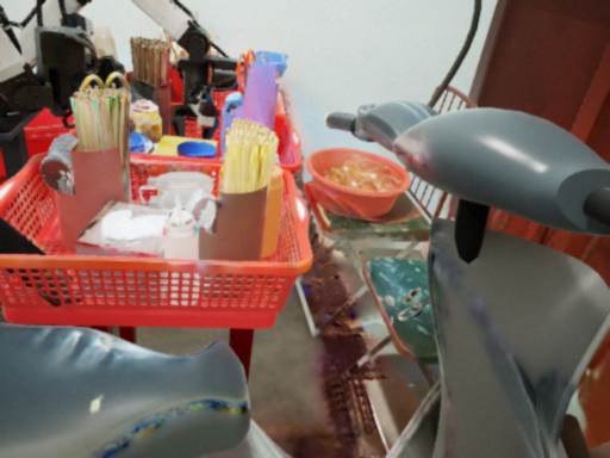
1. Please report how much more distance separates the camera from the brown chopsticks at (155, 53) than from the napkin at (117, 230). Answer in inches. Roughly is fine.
about 13 inches
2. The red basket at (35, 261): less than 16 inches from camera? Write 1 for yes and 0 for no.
0
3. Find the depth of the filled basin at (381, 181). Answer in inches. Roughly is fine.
about 65 inches
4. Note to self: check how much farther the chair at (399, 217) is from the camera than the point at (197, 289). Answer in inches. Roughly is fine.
about 34 inches
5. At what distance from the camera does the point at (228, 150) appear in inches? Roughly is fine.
about 26 inches
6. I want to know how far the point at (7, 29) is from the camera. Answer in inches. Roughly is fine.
about 29 inches
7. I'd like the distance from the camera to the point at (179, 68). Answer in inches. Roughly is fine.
about 45 inches
